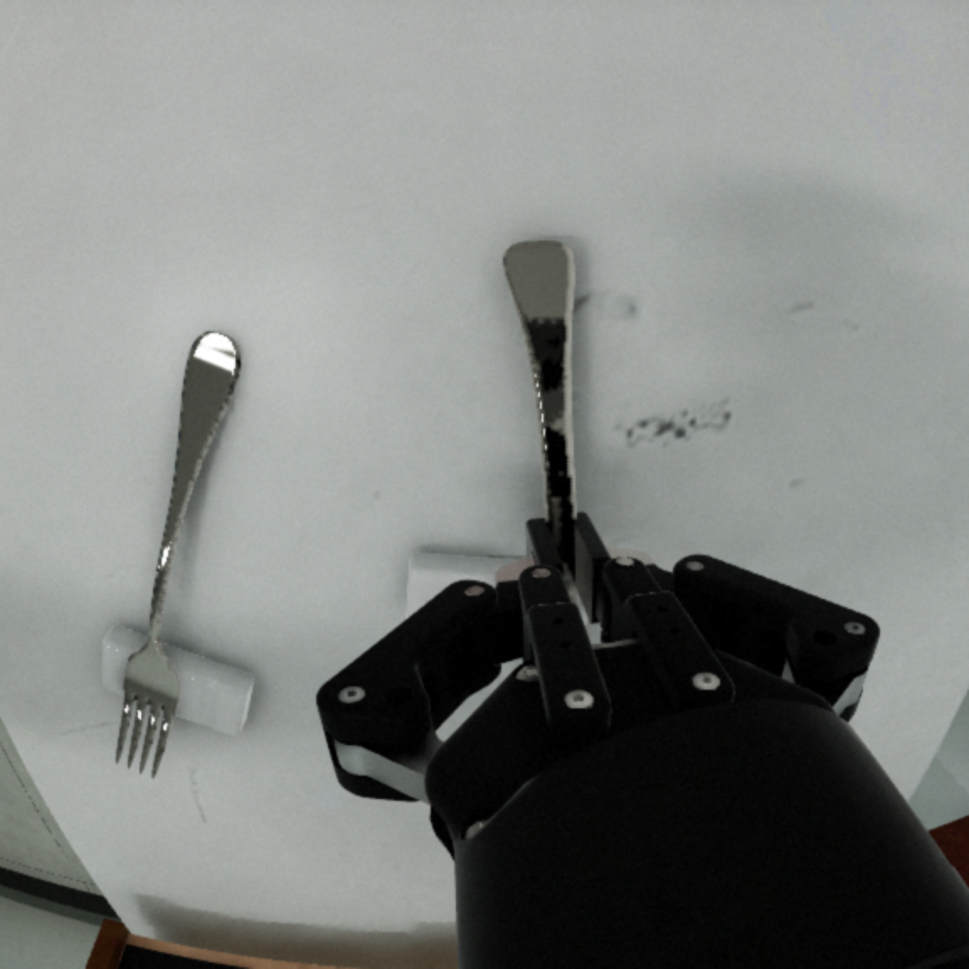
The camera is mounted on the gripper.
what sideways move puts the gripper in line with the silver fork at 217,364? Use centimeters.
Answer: 11.8cm to the left
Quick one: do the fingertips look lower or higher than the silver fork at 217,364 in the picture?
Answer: lower
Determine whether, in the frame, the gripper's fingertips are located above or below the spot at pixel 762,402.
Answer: below
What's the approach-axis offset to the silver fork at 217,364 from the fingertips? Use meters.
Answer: 0.023m
